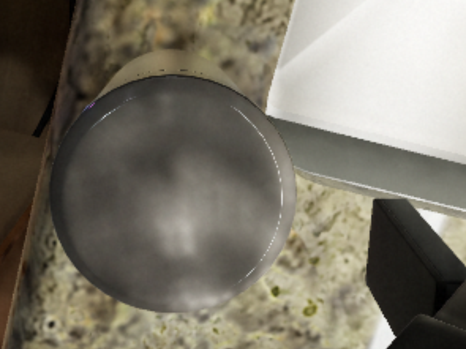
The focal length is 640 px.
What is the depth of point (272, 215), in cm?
17.1
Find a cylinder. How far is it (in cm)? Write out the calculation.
Position in the image: (146, 232)
Edge pixels: (85, 279), (258, 105)
Apparent span = √((258 - 85)² + (279 - 105)²) = 245 px
Actual span ≈ 6.6 cm
Distance from the camera = focal length · actual span / apparent span = 640 · 6.6 / 245 = 17.2 cm
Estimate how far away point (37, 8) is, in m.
1.115
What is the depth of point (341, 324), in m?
0.321
